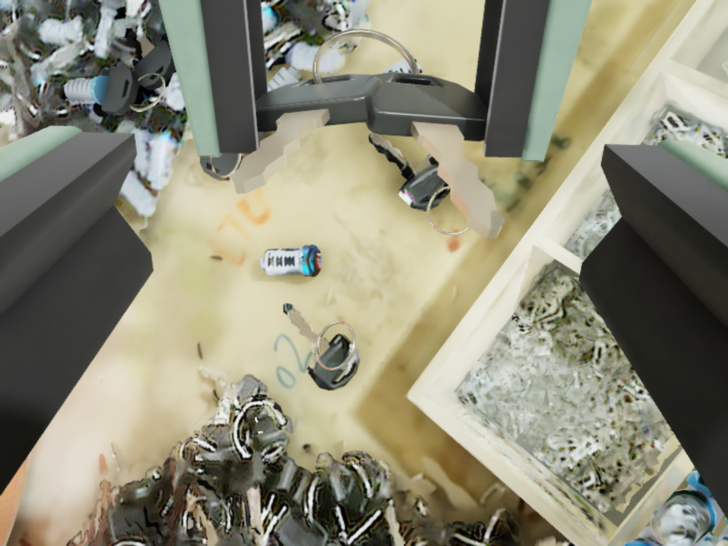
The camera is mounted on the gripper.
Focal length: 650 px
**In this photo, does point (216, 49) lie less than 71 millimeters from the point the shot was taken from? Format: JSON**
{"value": false}

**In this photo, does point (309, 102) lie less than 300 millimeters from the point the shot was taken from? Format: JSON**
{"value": true}

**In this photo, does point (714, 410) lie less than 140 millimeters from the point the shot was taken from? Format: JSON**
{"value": true}

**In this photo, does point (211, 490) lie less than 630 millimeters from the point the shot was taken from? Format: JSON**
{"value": true}

